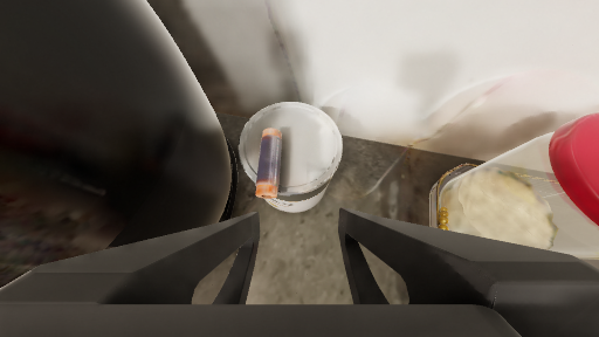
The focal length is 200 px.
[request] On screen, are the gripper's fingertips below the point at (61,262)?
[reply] no
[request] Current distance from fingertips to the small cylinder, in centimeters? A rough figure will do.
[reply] 6 centimetres
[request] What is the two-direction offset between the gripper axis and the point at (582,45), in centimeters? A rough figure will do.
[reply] right 21 centimetres / up 10 centimetres
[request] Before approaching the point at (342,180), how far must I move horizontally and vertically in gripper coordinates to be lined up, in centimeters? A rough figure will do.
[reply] right 6 centimetres / down 4 centimetres
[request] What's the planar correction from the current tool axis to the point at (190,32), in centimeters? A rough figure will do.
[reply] left 12 centimetres / up 14 centimetres
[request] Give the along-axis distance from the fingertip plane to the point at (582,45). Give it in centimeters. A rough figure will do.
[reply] 8 centimetres
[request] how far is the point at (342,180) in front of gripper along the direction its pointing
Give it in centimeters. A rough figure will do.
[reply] 17 centimetres
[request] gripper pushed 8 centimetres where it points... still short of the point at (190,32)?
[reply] yes
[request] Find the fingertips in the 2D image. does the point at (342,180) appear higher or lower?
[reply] higher
